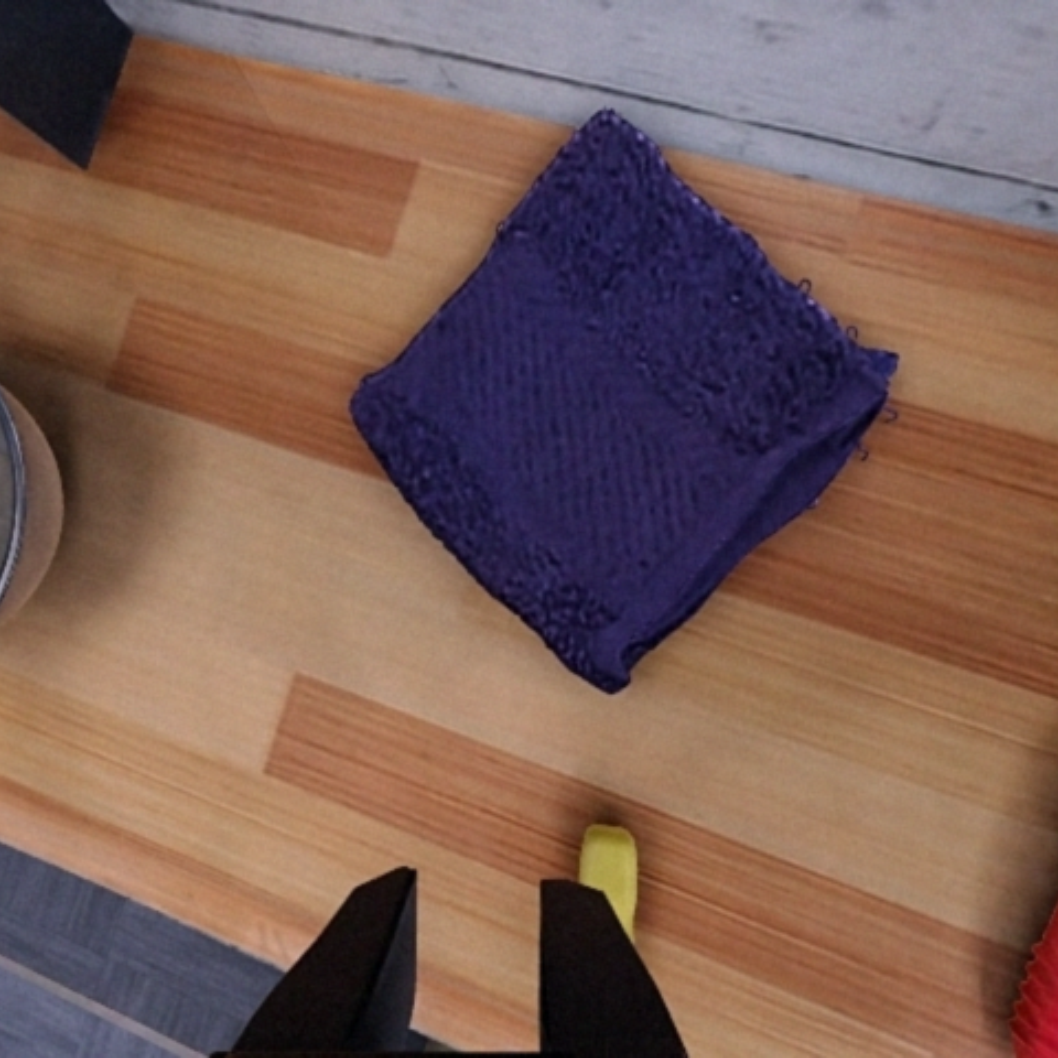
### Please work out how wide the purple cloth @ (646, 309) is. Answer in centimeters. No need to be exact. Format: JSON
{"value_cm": 10}

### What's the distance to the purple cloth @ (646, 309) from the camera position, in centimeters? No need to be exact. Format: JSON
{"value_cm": 13}

